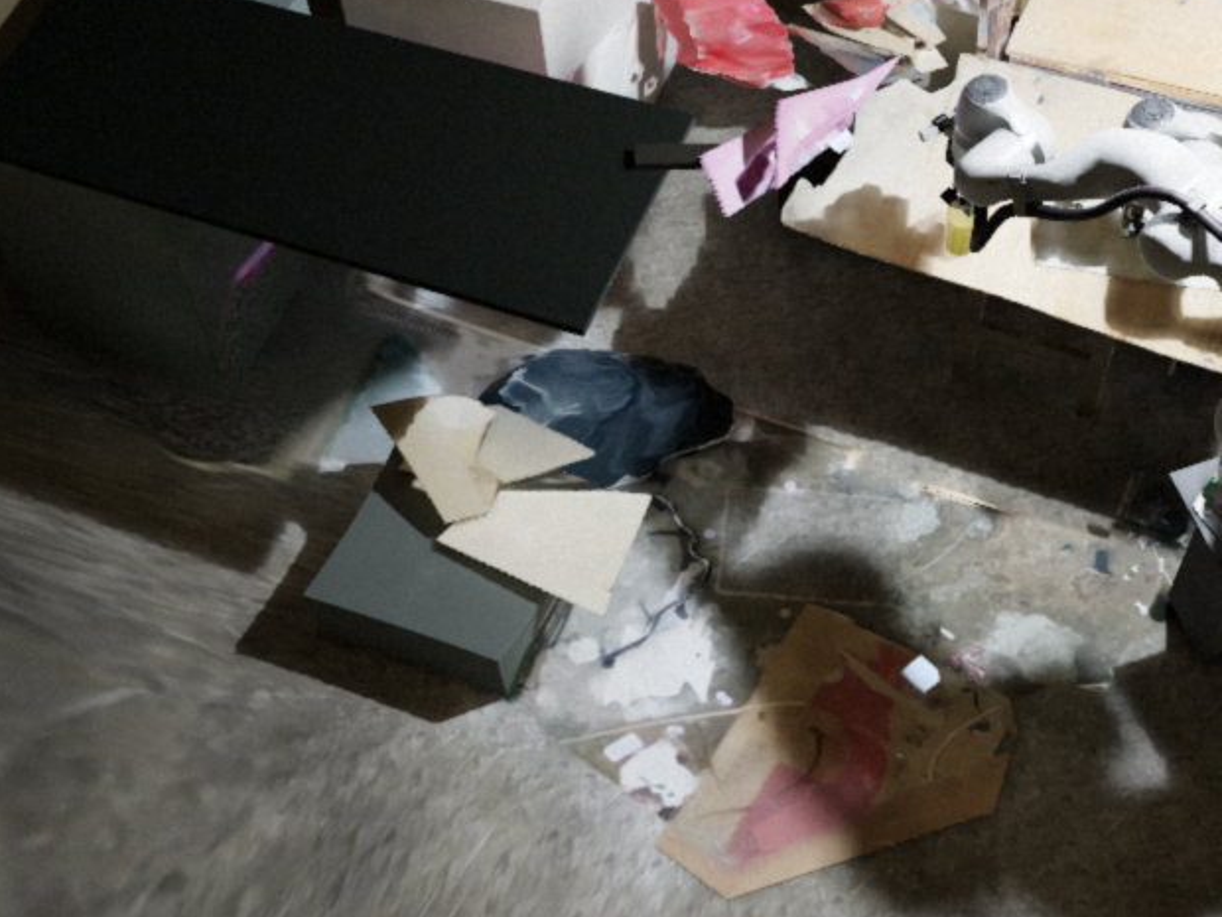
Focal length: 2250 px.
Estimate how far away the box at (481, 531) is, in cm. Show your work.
Real size ≈ 51.8 cm
Edges: (432, 670), (523, 416)
Size in pixels = sqrt((523 - 432)^2 + (670 - 416)^2) = 270 px
Depth = focal length * real size / size in pixels = 2250 * 51.8 / 270 = 431.7 cm
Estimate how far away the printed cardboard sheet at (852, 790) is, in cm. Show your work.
Real size ≈ 39.6 cm
Edges: (735, 720), (925, 834)
Size in pixels = sqrt((925 - 735)^2 + (834 - 720)^2) = 222 px
Depth = focal length * real size / size in pixels = 2250 * 39.6 / 222 = 401.4 cm
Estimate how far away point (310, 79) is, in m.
4.31
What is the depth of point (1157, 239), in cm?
332.2
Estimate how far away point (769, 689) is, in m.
4.16
